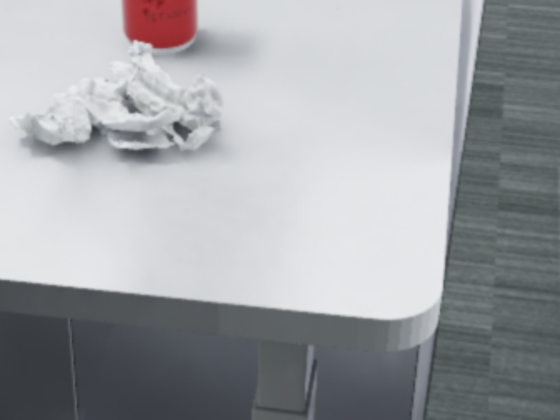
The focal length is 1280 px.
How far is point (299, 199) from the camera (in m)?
0.806
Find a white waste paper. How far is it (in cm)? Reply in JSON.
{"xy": [57, 115], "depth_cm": 84.5}
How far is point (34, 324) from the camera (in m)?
1.579
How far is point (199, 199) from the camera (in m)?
0.805
